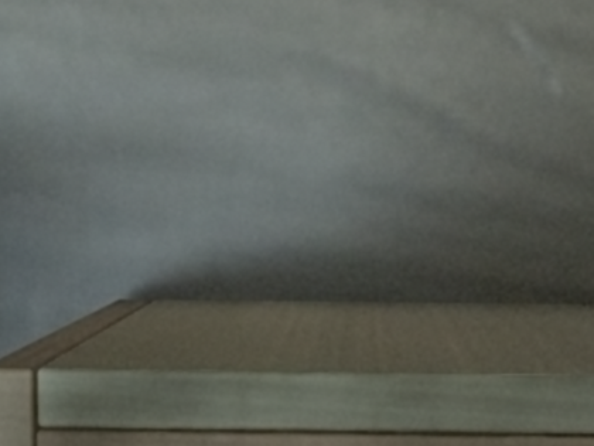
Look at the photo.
How far apart, point to point, are the surface at (x=293, y=0) and the surface at (x=217, y=162)? (in centimetres) Number only. 2.9
Of the surface at (x=282, y=411) and the surface at (x=224, y=33), which is a longer way from the camera? surface at (x=224, y=33)
I'd like the distance from the camera to the surface at (x=436, y=133). (in centimetres) Number only. 23.7
Could you estimate how far the surface at (x=293, y=0) is from the camera? (in centimetres) Number only. 23.7
Order the surface at (x=335, y=411) and the surface at (x=217, y=162) by distance to the camera: which is closest? surface at (x=335, y=411)
